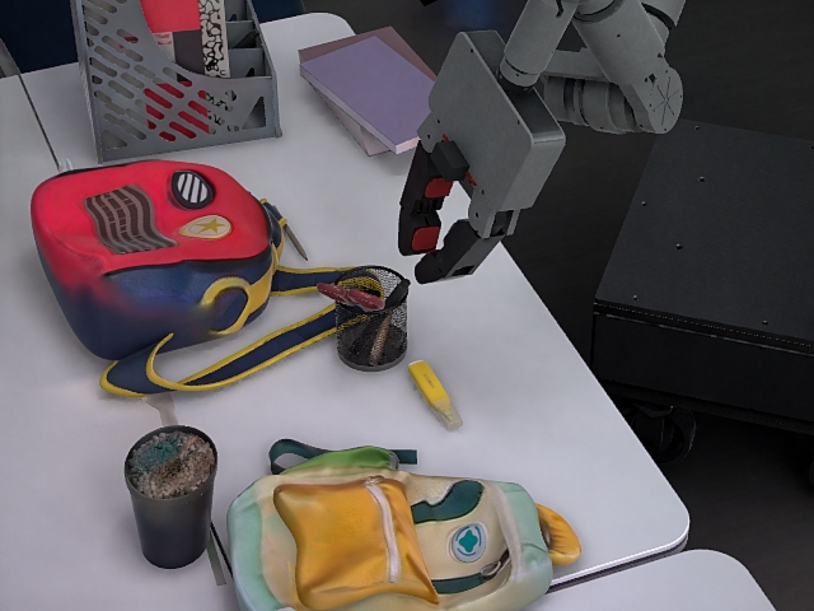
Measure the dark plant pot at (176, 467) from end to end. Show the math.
True size ≈ 15.6 cm
Edges: (171, 425), (171, 568)
Size in the image = 568 - 425 = 143 px
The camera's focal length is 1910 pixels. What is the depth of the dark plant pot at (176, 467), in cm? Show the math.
Depth = focal length * true size / size in the image = 1910 * 15.6 / 143 = 208.4 cm
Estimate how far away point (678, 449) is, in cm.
314.0
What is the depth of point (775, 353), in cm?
284.9
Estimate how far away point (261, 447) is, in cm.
220.9
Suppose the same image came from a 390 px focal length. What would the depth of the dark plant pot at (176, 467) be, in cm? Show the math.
Depth = focal length * true size / size in the image = 390 * 15.6 / 143 = 42.5 cm
